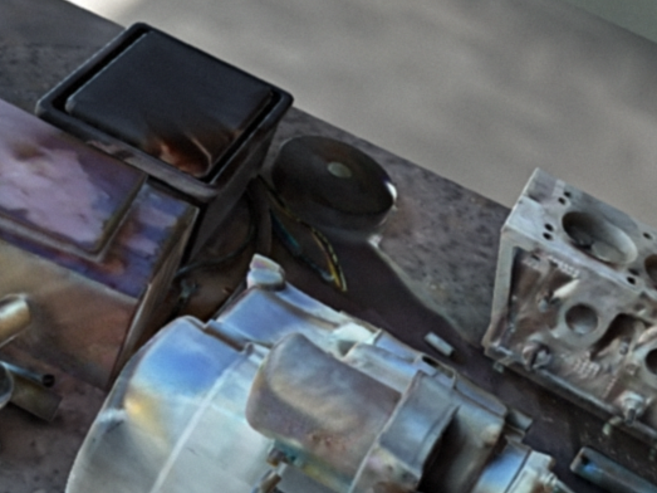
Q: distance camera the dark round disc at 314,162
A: About 1.255 metres
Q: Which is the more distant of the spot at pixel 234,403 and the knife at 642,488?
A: The knife at 642,488
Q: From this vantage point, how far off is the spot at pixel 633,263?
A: About 1.114 metres
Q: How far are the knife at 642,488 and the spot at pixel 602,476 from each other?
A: About 0.032 metres
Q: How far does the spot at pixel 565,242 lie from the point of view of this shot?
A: About 1.101 metres
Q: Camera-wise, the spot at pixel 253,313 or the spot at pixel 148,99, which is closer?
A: The spot at pixel 253,313
